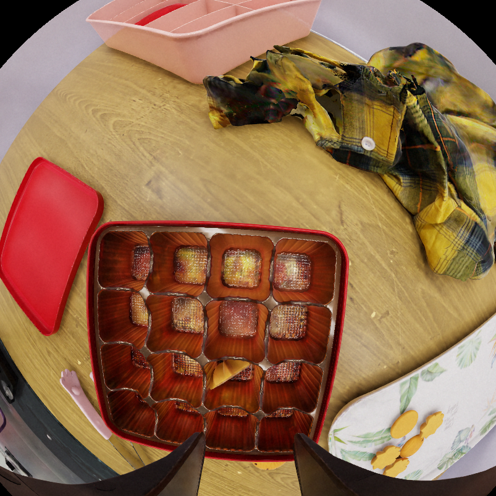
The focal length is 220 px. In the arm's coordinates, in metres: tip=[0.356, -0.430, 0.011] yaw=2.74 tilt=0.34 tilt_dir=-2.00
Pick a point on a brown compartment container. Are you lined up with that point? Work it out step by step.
Brown compartment container: at (149, 395)
Where the gripper would land: (249, 364)
Gap right in the image ≈ -0.077 m
Gap up in the image ≈ -0.012 m
Image right, in the arm's axes = (cos(yaw), sin(yaw)) = (cos(2.74), sin(2.74)) = (-0.920, 0.391)
Image up, in the arm's axes = (-sin(yaw), cos(yaw)) = (-0.391, -0.920)
Move = gap right × image right + gap up × image up = -0.077 × (-0.920, 0.391) + (-0.012) × (-0.391, -0.920) = (0.076, -0.019) m
Target = tip + move = (0.356, -0.430) + (0.076, -0.019) = (0.432, -0.449) m
Distance to move = √(0.076² + (-0.019)²) = 0.078 m
Lined up (within 0.02 m)? 0.078 ≥ 0.02, so no
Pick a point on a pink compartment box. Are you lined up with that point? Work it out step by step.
Pink compartment box: at (221, 34)
Where the gripper would land: (249, 364)
Gap right in the image ≈ -0.025 m
Gap up in the image ≈ 0.313 m
Image right, in the arm's axes = (cos(yaw), sin(yaw)) = (cos(2.74), sin(2.74)) = (-0.920, 0.391)
Image up, in the arm's axes = (-sin(yaw), cos(yaw)) = (-0.391, -0.920)
Move = gap right × image right + gap up × image up = -0.025 × (-0.920, 0.391) + 0.313 × (-0.391, -0.920) = (-0.099, -0.298) m
Target = tip + move = (0.356, -0.430) + (-0.099, -0.298) = (0.257, -0.728) m
Distance to move = √((-0.099)² + (-0.298)²) = 0.314 m
Lined up (within 0.02 m)? 0.314 ≥ 0.02, so no
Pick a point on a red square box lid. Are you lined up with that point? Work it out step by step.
Red square box lid: at (45, 236)
Where the gripper would land: (249, 364)
Gap right in the image ≈ -0.252 m
Gap up in the image ≈ 0.130 m
Image right, in the arm's axes = (cos(yaw), sin(yaw)) = (cos(2.74), sin(2.74)) = (-0.920, 0.391)
Image up, in the arm's axes = (-sin(yaw), cos(yaw)) = (-0.391, -0.920)
Move = gap right × image right + gap up × image up = -0.252 × (-0.920, 0.391) + 0.130 × (-0.391, -0.920) = (0.181, -0.218) m
Target = tip + move = (0.356, -0.430) + (0.181, -0.218) = (0.537, -0.648) m
Distance to move = √(0.181² + (-0.218)²) = 0.283 m
Lined up (within 0.02 m)? 0.283 ≥ 0.02, so no
